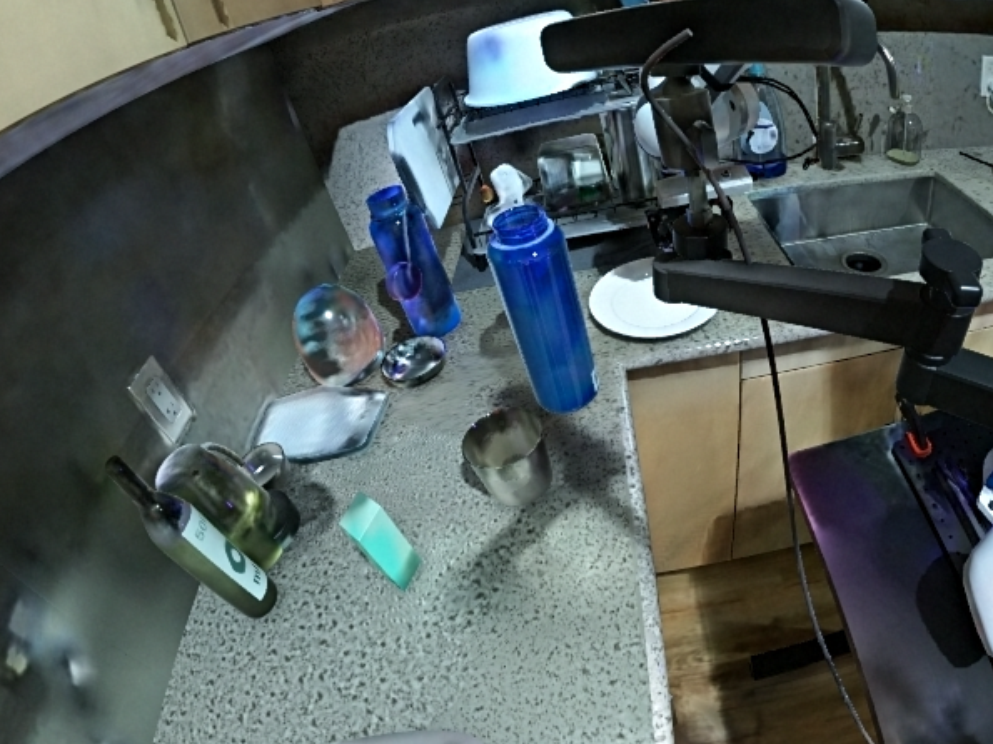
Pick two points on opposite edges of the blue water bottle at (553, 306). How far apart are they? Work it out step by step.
Actual size ≈ 9.0 cm
Opposite edges: (507, 318), (580, 300)
Apparent size = √((580 - 507)² + (318 - 300)²) = 75 px
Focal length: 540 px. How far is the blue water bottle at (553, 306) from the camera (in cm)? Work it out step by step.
Distance from the camera = focal length · actual size / apparent size = 540 · 9.0 / 75 = 64.8 cm
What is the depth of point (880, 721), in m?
0.389
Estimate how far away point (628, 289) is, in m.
0.916
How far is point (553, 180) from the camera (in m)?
1.033
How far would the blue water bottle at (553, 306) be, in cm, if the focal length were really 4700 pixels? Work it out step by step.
Distance from the camera = focal length · actual size / apparent size = 4700 · 9.0 / 75 = 564.0 cm
